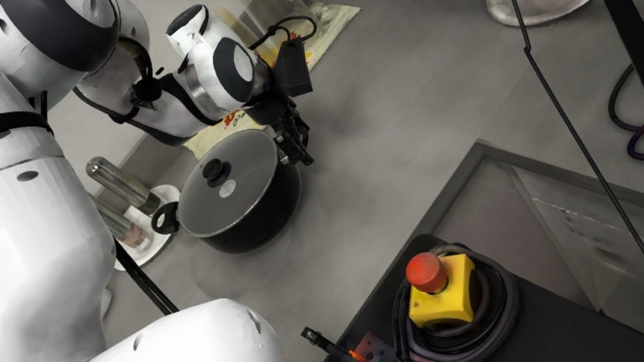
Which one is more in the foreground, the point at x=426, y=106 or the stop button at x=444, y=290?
the stop button at x=444, y=290
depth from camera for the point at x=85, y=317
~45.7cm
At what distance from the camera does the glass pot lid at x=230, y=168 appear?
~114.9cm
